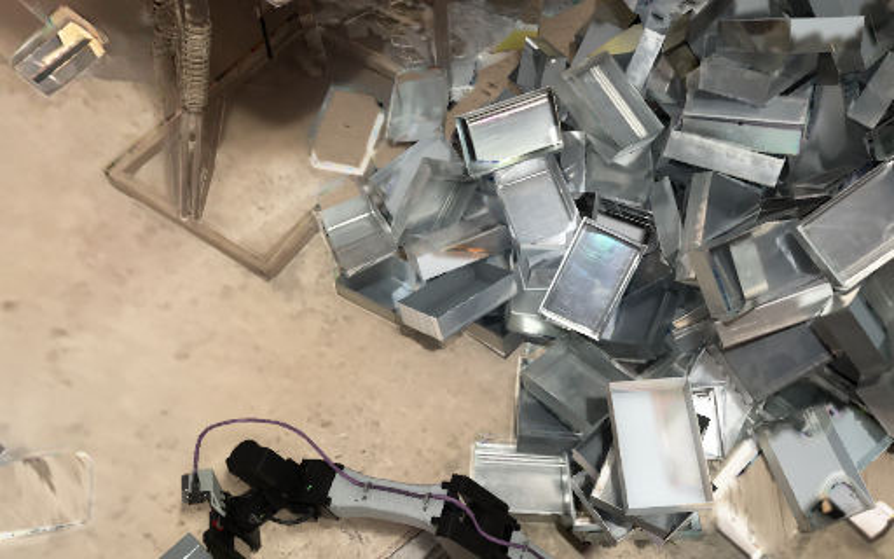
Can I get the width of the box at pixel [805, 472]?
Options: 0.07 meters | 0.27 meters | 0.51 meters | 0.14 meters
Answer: 0.14 meters
